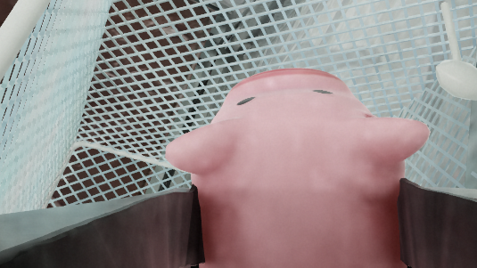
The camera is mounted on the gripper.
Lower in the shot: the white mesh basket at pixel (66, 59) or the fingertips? the fingertips
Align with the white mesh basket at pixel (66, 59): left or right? left
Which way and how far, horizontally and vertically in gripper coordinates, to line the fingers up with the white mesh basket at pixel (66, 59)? left: 5.2 cm, up: 1.6 cm
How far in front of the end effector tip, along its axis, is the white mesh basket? 5.5 cm
